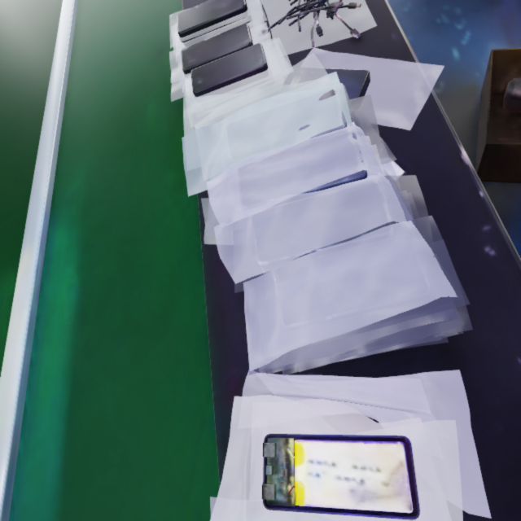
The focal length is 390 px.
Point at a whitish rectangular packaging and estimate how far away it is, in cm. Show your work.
Location: (361, 285)
Opposite edges: (246, 324), (432, 257)
Size in the image = √((432 - 246)² + (324 - 257)²) = 198 px
Actual size ≈ 18.1 cm
Depth = focal length × actual size / size in the image = 390 × 18.1 / 198 = 35.7 cm
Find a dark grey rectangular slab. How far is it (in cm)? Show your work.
Location: (221, 43)
Opposite edges: (181, 62), (250, 32)
Size in the image = √((250 - 181)² + (62 - 32)²) = 75 px
Actual size ≈ 13.9 cm
Depth = focal length × actual size / size in the image = 390 × 13.9 / 75 = 72.3 cm
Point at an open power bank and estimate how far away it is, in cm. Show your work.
Location: (337, 475)
Opposite edges: (263, 474), (415, 478)
Size in the image = √((415 - 263)² + (478 - 474)²) = 152 px
Actual size ≈ 14.0 cm
Depth = focal length × actual size / size in the image = 390 × 14.0 / 152 = 35.9 cm
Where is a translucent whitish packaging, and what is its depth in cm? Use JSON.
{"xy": [319, 76], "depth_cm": 48.1}
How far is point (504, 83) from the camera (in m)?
1.336
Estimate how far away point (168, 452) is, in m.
0.497
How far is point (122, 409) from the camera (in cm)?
54.0
